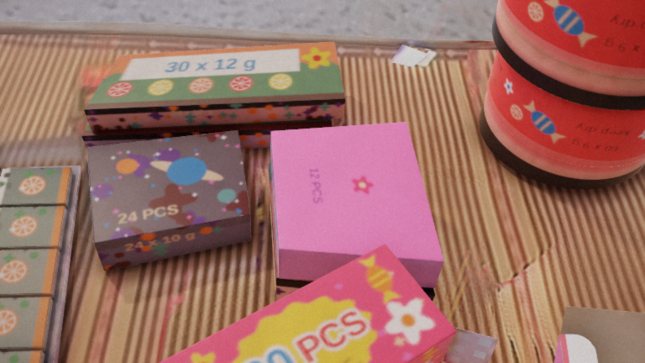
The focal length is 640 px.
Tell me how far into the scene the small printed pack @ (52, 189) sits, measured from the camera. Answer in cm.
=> about 63.3 cm
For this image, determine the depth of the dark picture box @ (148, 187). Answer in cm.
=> about 60.3 cm
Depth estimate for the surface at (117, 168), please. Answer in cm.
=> about 61.8 cm
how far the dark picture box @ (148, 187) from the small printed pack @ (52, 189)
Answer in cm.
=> about 10.8 cm
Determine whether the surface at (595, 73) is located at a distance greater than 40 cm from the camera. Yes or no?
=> yes
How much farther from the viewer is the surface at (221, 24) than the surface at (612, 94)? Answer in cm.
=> about 97.3 cm
